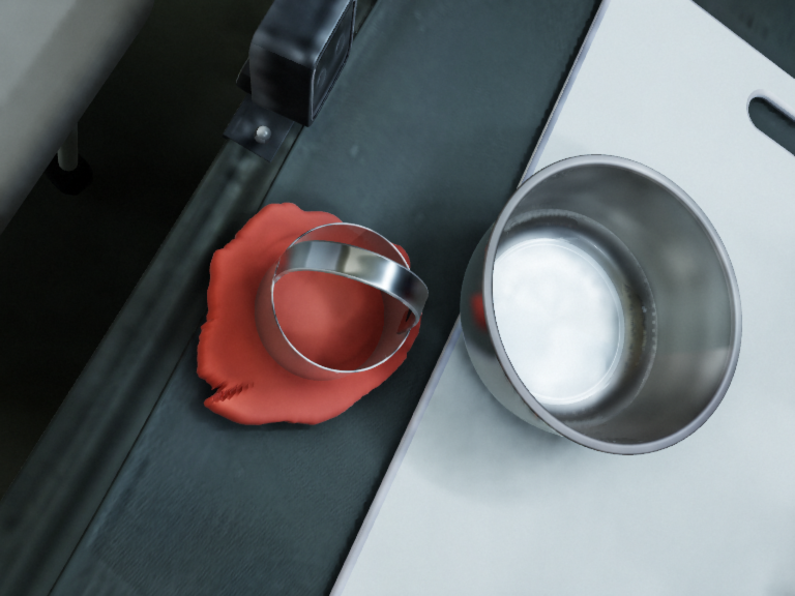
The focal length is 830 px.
Query: Teleop here, how wide is the small metal biscuit cutter at (345, 252) so I can set the jaws?
Result: Somewhere near 63 mm.
Query: Now determine: the metal bowl at (630, 364) or the small metal biscuit cutter at (345, 252), which is farther from the camera?
Result: Looks like the metal bowl.
